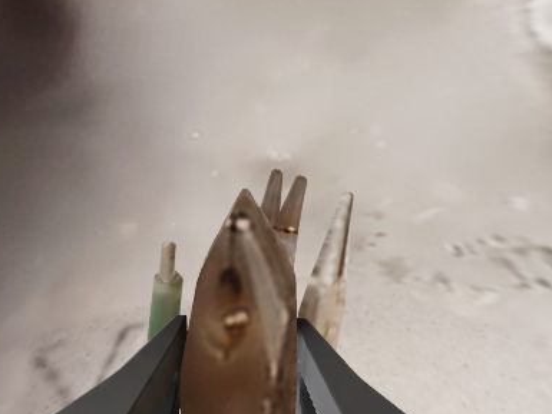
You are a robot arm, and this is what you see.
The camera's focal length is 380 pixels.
[request] What depth does the camera see the red handled pliers @ [255, 406] at (centimetres)?
[reply] 10.3 centimeters
[request] What depth does the camera see pixel [546, 351] at (centimetres)?
[reply] 12.2 centimeters
[request] What depth does the camera see pixel [156, 267] at (centimetres)?
[reply] 14.2 centimeters
[request] What depth does the camera see pixel [19, 204] at (centimetres)?
[reply] 9.9 centimeters
